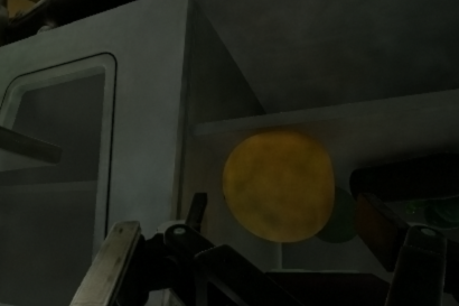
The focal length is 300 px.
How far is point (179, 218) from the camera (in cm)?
18.4
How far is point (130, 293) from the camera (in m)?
0.100
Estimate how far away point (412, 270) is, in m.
0.086
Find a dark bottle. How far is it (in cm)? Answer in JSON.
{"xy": [447, 170], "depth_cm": 19.1}
